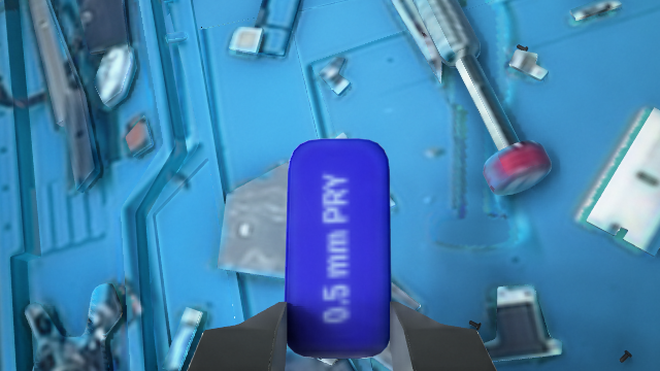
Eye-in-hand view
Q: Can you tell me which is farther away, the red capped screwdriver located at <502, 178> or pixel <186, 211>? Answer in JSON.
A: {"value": "pixel <186, 211>"}
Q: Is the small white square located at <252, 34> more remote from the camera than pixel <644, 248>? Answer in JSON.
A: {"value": true}
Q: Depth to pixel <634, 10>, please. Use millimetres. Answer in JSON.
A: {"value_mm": 235}
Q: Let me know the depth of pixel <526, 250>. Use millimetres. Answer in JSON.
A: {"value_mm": 223}
